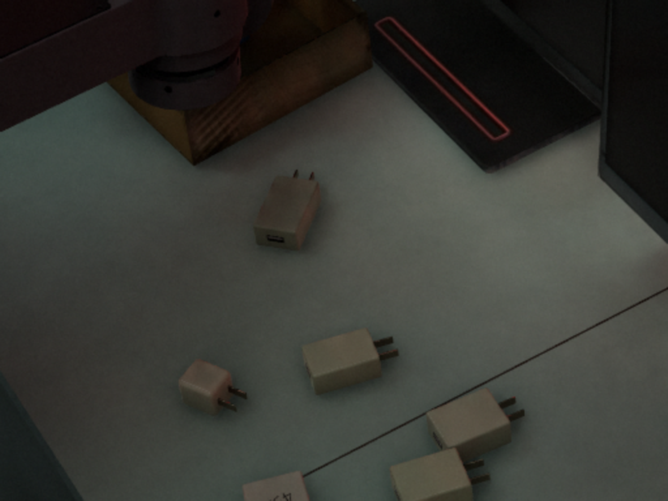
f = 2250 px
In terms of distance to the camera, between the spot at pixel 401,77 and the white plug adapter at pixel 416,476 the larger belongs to the spot at pixel 401,77.
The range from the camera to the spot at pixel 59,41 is 4 ft.
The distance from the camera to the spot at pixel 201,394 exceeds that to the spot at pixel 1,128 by 1 ft.
